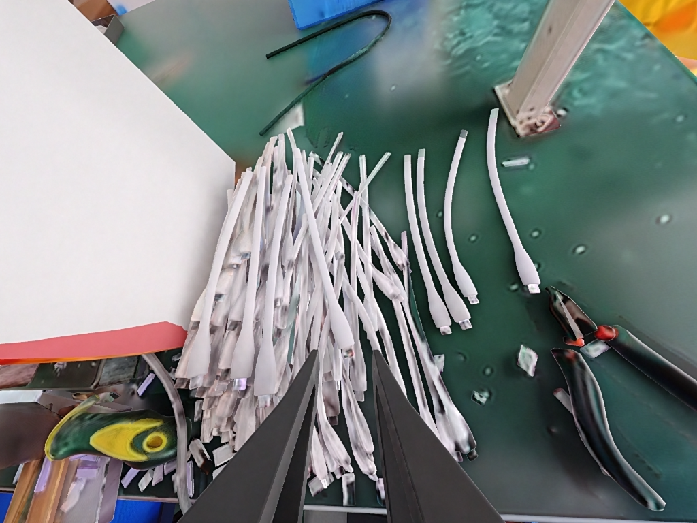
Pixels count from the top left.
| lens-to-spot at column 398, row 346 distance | 17.3 cm |
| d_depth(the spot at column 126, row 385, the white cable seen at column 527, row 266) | 4.7 cm |
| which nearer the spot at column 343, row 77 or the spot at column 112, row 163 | the spot at column 112, row 163 |
